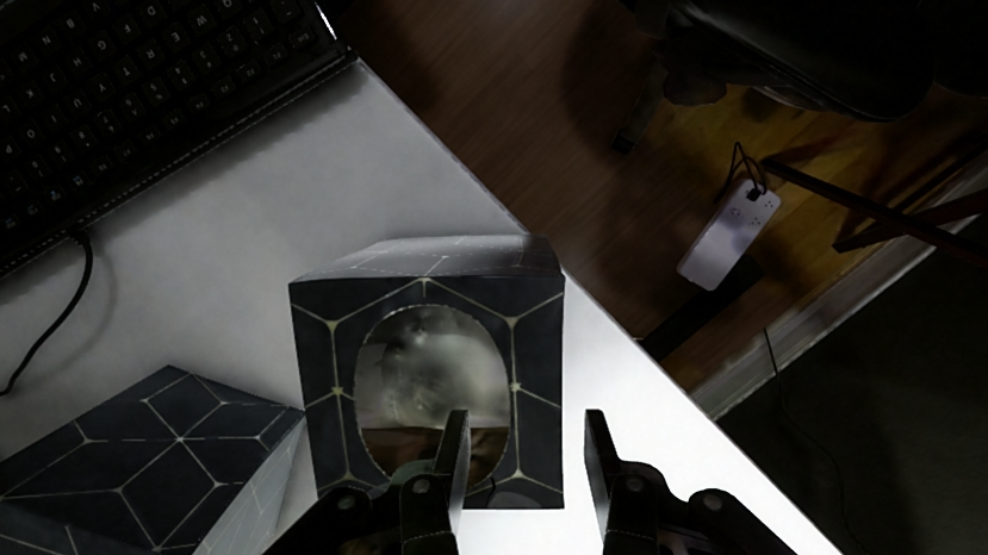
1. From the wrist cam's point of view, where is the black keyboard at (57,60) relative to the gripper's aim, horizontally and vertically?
28.2 cm to the left / 15.8 cm up
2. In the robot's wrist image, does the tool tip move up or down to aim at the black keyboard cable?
up
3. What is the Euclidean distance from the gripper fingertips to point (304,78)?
approx. 23.7 cm
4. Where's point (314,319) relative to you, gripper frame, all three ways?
8.7 cm to the left / 3.4 cm up / 2.4 cm forward
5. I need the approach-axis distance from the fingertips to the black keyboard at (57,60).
approx. 14.1 cm
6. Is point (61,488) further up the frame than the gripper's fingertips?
no
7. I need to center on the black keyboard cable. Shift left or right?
left
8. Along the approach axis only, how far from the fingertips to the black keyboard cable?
approx. 14.4 cm
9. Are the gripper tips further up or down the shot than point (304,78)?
down
